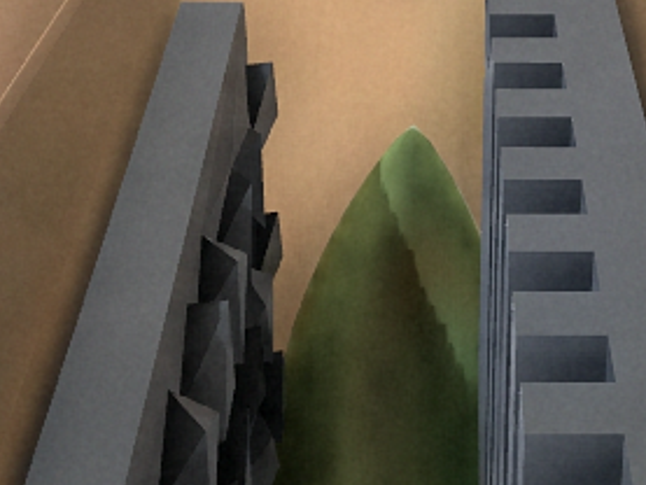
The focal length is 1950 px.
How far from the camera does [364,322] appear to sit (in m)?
0.069

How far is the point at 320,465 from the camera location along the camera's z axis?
0.069 meters

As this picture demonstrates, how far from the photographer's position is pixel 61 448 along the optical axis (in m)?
0.040

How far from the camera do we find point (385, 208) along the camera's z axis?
7.1 centimetres

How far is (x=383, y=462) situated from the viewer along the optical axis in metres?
0.068

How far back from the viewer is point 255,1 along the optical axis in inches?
3.79

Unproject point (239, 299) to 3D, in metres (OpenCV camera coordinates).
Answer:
(-0.002, 0.002, 0.052)

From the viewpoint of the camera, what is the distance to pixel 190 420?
4.4 cm

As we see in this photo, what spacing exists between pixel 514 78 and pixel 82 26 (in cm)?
1.3

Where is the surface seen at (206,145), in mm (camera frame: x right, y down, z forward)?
(-3, -3, 53)

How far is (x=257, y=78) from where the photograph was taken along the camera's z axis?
0.063 m

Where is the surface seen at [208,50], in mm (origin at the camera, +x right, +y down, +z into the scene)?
(-3, -6, 60)

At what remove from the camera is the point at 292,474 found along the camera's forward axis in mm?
69
